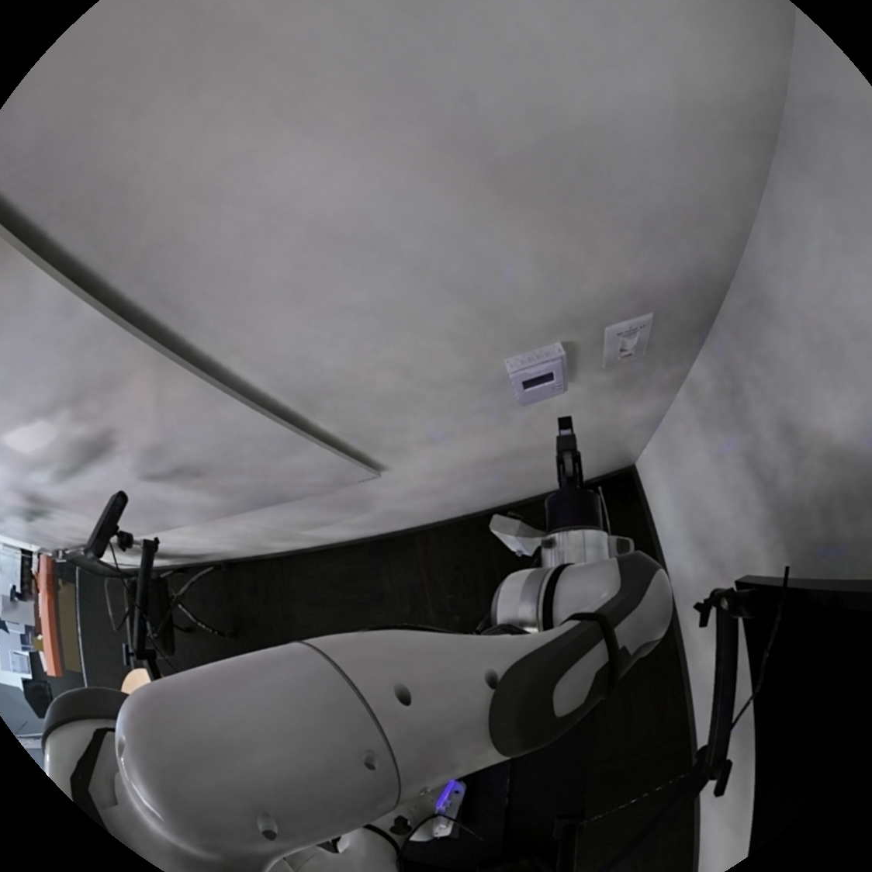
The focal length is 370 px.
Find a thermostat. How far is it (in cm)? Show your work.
Pixel: (538, 379)
Edge pixels: (512, 383), (566, 365)
Span in pixels = √((566 − 512)² + (383 − 365)²) = 57 px
True span ≈ 8.3 cm
Distance = focal length × true span / span in pixels = 370 × 8.3 / 57 = 53.9 cm
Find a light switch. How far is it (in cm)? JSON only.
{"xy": [634, 327], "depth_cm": 47.2}
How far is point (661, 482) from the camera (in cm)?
104.1
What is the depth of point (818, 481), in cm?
30.2
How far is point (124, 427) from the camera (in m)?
0.409
